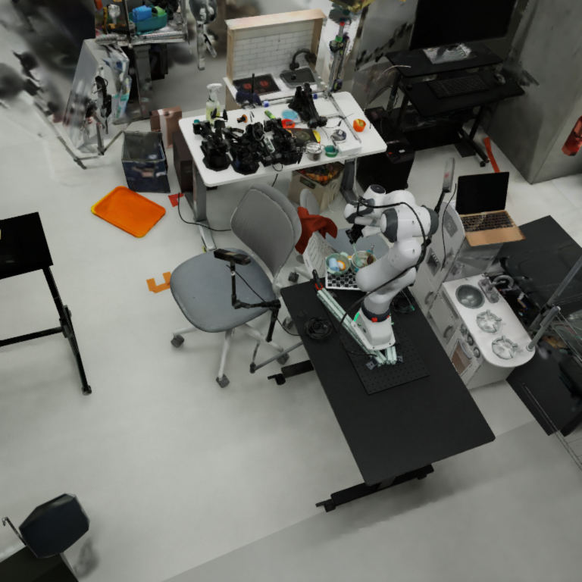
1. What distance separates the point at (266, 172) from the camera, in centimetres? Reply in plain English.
The photo places the point at (266, 172) at a depth of 361 centimetres.
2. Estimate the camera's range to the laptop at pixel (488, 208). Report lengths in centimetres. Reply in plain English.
The range from the camera to the laptop at pixel (488, 208) is 330 centimetres.
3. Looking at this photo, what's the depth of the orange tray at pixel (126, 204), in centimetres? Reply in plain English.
Measured from the camera, the orange tray at pixel (126, 204) is 420 centimetres away.
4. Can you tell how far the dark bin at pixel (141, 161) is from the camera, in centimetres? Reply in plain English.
The dark bin at pixel (141, 161) appears at a camera distance of 417 centimetres.
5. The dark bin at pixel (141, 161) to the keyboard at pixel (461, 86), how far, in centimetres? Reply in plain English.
distance from the dark bin at pixel (141, 161) to the keyboard at pixel (461, 86) is roughly 222 centimetres
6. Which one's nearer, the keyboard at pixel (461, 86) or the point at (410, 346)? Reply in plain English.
In the comparison between the keyboard at pixel (461, 86) and the point at (410, 346), the closer to the camera is the point at (410, 346).
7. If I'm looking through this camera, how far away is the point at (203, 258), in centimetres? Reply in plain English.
In camera coordinates, the point at (203, 258) has a depth of 330 centimetres.
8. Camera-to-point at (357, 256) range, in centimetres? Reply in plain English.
The distance between the camera and the point at (357, 256) comes out to 294 centimetres.
